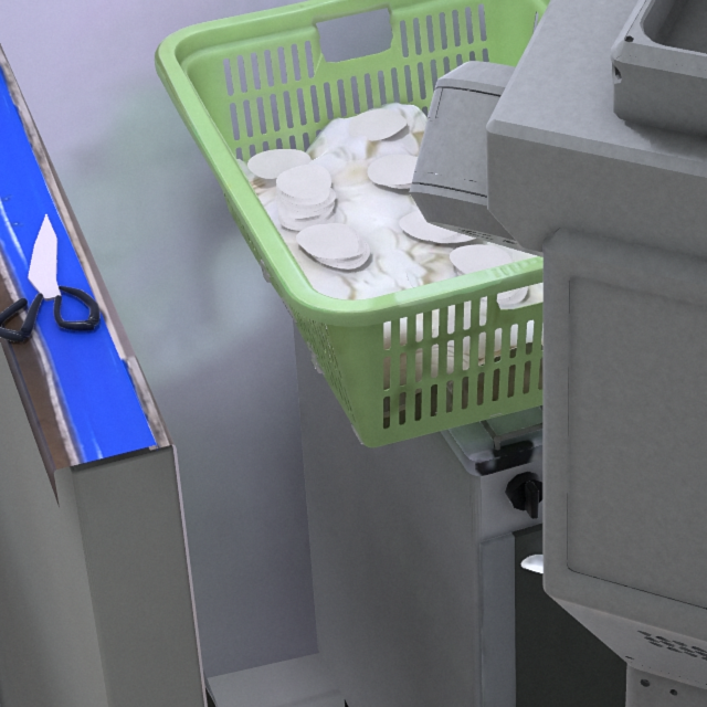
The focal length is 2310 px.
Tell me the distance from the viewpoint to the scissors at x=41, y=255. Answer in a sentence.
That's 1.74 m.
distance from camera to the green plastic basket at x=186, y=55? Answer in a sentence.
The depth is 2.32 m.
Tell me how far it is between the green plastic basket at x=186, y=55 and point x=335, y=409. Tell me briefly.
Somewhere around 0.43 m.
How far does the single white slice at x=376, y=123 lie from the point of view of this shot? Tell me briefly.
Around 2.37 m.
